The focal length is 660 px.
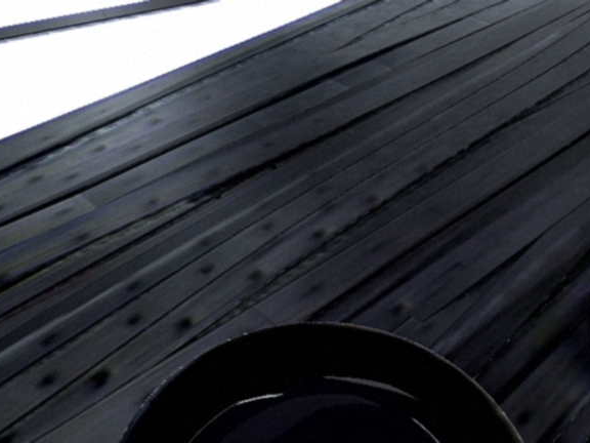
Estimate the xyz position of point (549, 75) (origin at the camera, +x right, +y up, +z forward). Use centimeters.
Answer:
(11.2, 6.4, 29.1)

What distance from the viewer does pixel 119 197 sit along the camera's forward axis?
0.218m

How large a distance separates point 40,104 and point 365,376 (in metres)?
0.220

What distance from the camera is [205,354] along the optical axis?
0.119m

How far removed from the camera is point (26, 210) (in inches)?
8.44

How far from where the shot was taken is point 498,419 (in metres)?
0.108

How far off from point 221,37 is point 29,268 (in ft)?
0.633

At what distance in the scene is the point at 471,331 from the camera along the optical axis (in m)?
0.172

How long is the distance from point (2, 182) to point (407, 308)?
146mm

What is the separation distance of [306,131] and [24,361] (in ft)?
0.428

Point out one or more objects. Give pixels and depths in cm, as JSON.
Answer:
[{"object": "black strap", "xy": [156, 5], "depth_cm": 37.3}, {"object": "black straps", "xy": [390, 236], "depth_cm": 20.5}]

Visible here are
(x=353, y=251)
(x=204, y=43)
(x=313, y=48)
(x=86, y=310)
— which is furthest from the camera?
(x=204, y=43)

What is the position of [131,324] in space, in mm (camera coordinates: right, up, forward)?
(-43, -27, 175)

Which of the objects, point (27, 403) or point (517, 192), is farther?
point (517, 192)

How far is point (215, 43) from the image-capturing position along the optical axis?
0.337 meters

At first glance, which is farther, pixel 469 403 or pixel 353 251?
pixel 353 251

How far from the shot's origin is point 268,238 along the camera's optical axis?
20.2 cm

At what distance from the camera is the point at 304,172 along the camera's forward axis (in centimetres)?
22.8
